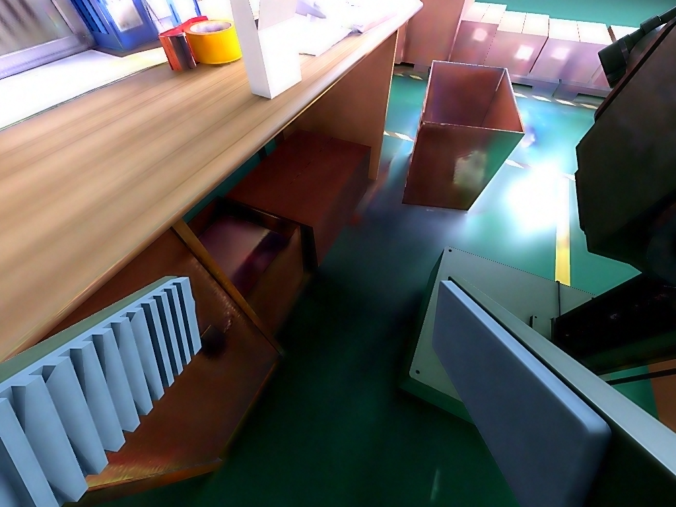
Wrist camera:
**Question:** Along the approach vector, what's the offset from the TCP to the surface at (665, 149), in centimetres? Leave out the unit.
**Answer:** 22.8

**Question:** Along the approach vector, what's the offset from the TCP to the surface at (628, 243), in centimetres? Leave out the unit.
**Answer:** 22.8

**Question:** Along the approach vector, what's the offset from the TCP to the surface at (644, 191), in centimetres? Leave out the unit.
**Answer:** 22.1

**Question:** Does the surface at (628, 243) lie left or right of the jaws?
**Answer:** right

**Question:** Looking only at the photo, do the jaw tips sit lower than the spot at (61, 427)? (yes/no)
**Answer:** No

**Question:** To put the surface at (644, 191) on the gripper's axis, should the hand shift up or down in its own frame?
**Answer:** up

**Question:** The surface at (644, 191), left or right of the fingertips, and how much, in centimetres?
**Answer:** right: 35.0

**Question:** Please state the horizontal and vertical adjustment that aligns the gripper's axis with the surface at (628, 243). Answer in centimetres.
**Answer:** right: 35.9; down: 3.7

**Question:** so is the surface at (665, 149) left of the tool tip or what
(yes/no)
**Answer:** No

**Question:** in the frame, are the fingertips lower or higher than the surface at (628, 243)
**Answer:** Lower

